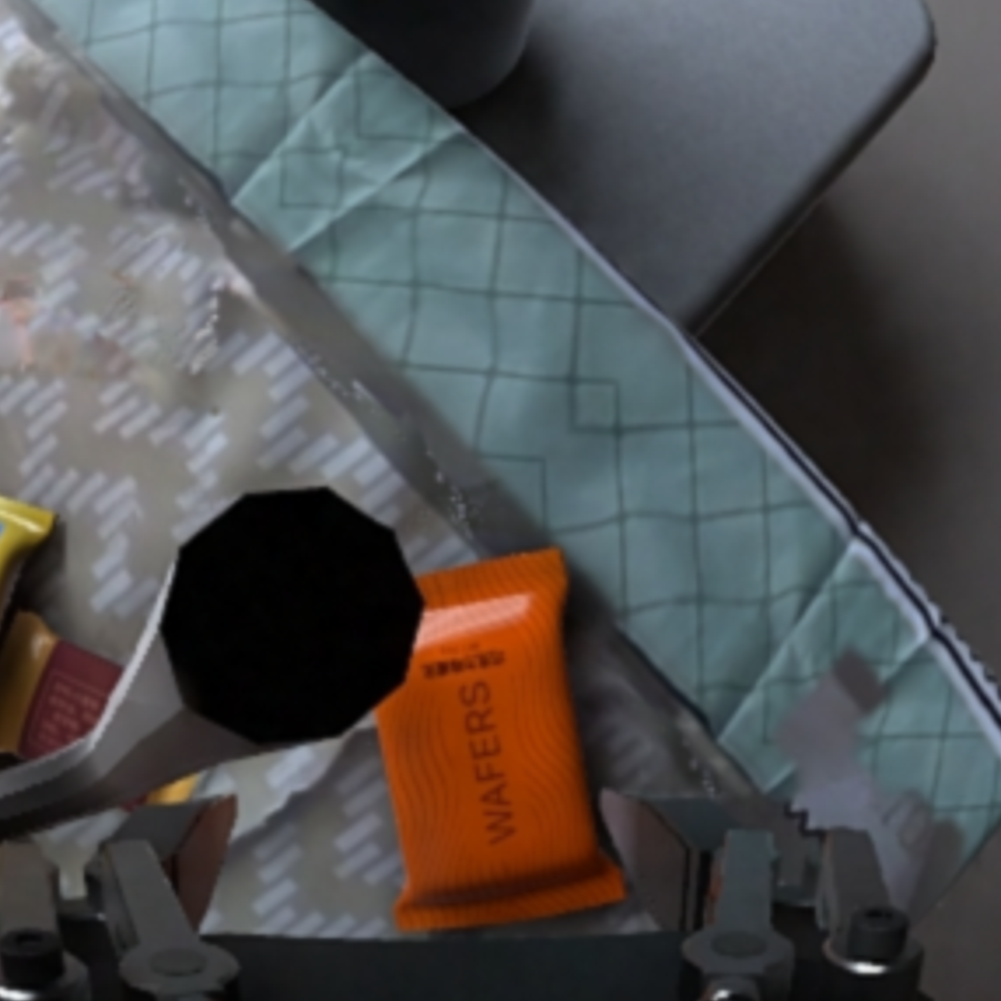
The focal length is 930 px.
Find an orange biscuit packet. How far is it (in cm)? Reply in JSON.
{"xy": [491, 733], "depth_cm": 24.2}
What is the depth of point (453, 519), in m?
0.265
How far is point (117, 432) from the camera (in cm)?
26.8
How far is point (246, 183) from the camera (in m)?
0.277
